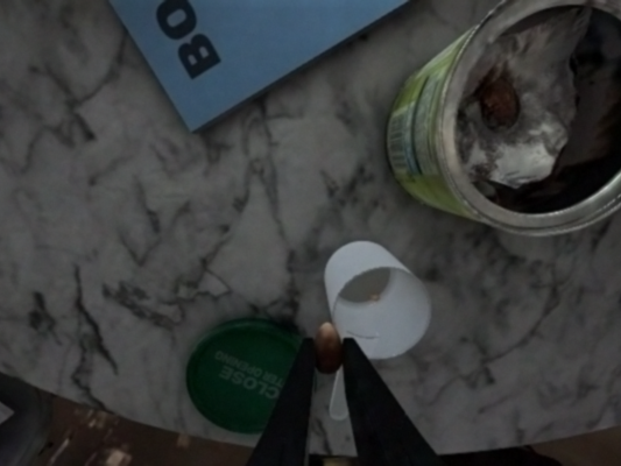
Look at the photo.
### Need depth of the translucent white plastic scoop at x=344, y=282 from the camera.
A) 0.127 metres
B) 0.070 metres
A

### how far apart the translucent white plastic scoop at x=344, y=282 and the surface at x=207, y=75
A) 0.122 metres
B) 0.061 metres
A

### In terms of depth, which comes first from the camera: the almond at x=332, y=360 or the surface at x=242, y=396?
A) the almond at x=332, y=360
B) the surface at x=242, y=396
A

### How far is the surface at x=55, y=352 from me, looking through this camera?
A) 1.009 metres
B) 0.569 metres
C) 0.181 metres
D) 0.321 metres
C

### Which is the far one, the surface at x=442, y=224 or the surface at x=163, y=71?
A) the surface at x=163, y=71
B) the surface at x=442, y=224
B

